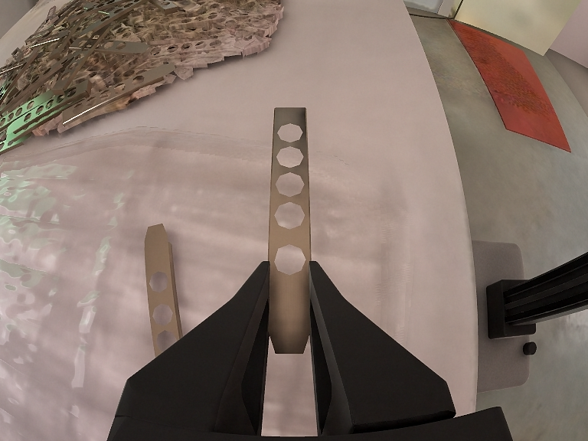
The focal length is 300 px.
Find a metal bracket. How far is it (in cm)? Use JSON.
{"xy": [286, 298], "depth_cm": 11.0}
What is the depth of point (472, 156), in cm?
117.5
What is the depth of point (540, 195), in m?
1.098
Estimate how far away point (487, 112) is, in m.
1.307
